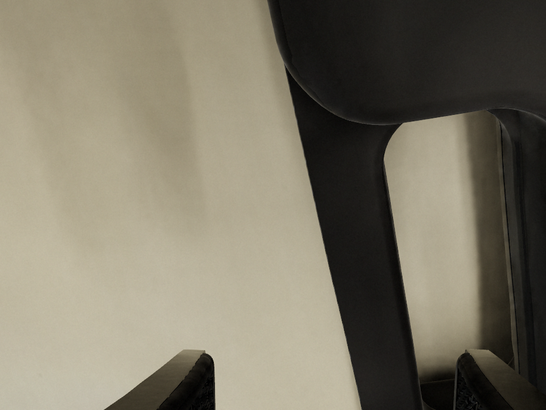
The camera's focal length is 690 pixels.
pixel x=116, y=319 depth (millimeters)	196
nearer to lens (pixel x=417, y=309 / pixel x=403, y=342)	pixel x=403, y=342
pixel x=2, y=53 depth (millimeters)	158
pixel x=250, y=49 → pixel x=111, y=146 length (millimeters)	42
